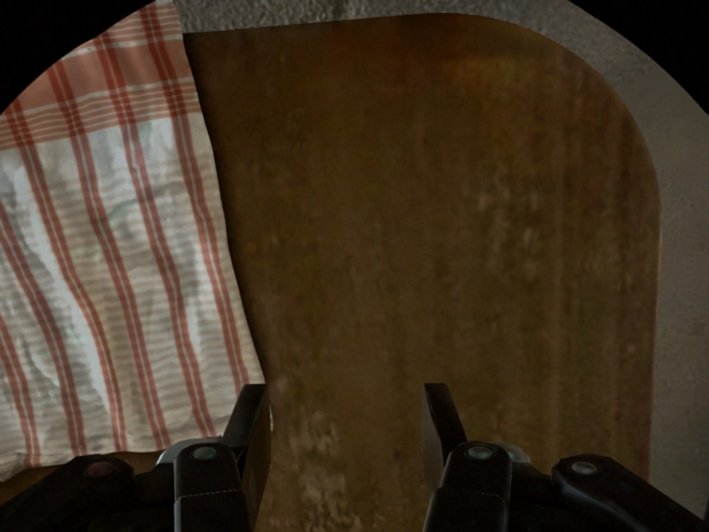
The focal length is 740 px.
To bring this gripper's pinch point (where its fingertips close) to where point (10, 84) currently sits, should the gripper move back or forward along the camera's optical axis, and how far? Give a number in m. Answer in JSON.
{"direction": "back", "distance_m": 0.174}

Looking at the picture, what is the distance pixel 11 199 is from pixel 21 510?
334 mm

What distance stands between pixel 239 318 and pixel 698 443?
127.9cm

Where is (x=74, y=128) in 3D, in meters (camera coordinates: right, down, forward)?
(-0.154, -0.075, 0.407)

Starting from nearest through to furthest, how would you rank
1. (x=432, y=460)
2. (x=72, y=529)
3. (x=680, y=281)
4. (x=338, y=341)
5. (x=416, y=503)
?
1. (x=72, y=529)
2. (x=432, y=460)
3. (x=338, y=341)
4. (x=416, y=503)
5. (x=680, y=281)

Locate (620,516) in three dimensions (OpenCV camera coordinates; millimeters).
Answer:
(44, 41, 123)

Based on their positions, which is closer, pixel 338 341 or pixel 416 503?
pixel 338 341

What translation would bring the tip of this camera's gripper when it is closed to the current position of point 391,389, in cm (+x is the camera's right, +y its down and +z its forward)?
(2.6, 4.0, 28.4)

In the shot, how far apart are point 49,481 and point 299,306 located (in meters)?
0.323

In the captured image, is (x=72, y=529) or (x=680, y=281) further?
(x=680, y=281)

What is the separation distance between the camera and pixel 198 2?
1.142m

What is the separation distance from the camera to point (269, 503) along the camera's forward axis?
0.497 m

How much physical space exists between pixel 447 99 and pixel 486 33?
4.1cm

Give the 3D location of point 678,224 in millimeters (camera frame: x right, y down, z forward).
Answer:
(565, -73, 1296)

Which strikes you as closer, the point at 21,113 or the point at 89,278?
the point at 21,113

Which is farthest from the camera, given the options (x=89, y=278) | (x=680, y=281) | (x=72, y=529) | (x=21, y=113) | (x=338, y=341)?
(x=680, y=281)

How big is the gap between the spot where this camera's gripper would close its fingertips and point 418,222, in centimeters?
26.2

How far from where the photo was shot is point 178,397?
462mm

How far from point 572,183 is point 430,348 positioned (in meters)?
0.132

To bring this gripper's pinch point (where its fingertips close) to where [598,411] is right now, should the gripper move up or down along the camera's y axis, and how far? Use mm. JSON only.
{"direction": "down", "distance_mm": 56}

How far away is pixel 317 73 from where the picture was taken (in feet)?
1.351

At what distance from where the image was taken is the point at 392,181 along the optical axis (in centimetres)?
43.3

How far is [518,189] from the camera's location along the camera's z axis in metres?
0.438

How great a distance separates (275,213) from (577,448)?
0.254m

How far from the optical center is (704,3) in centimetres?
1.6

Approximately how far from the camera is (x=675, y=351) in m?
1.377

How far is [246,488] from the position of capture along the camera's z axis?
5.90 inches
